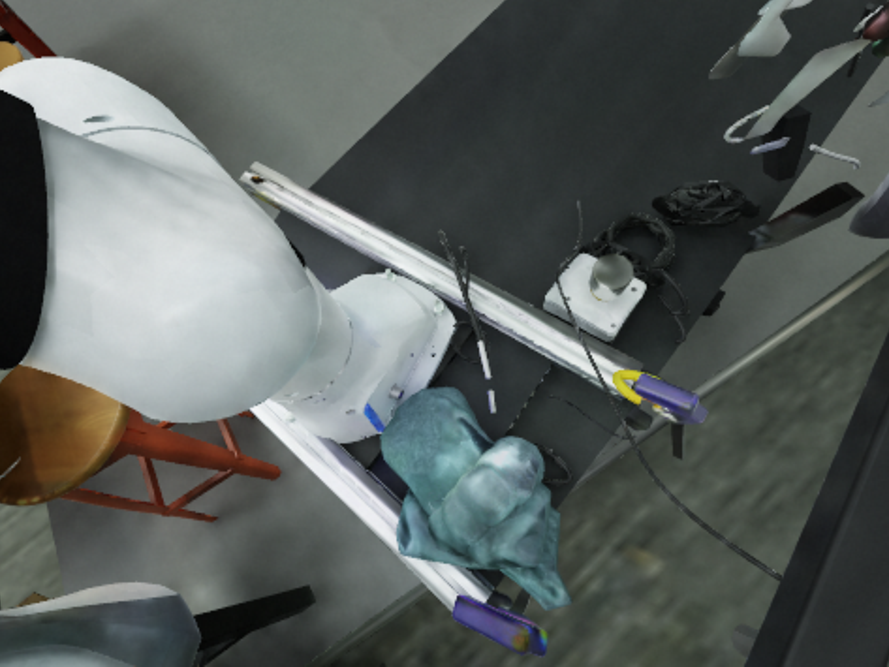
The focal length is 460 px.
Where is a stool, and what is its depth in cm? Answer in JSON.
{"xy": [27, 419], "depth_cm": 91.5}
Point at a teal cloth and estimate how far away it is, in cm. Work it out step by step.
Position in the image: (444, 455)
Endpoints: (400, 513), (548, 489)
Size in the image = sqrt((548 - 400)^2 + (513 - 489)^2) = 150 px
True size: about 14.8 cm
Depth = focal length * true size / size in the image = 460 * 14.8 / 150 = 45.4 cm
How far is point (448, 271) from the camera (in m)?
0.576
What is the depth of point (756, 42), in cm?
31.3
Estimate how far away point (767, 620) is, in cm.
12.0
